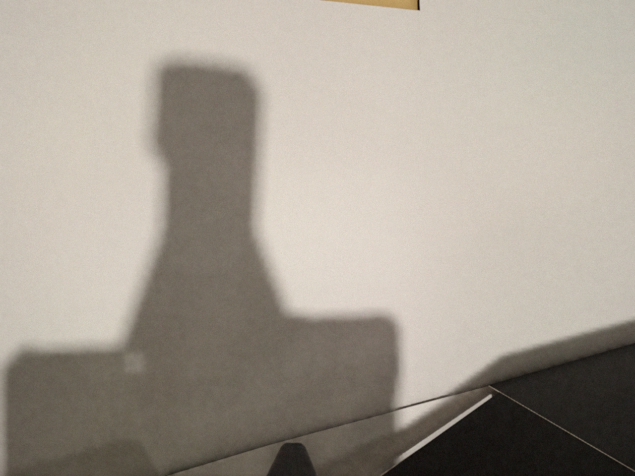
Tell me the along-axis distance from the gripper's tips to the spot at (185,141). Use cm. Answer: 5.4 centimetres.
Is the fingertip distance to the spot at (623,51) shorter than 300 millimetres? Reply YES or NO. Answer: YES.
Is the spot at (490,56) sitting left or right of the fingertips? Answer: Right.
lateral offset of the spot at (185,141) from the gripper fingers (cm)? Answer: Left: 3.0 centimetres.
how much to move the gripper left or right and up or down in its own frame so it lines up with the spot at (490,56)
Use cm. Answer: Right: 6.4 centimetres, up: 8.4 centimetres.
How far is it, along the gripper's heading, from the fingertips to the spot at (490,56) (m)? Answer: 0.085 metres.
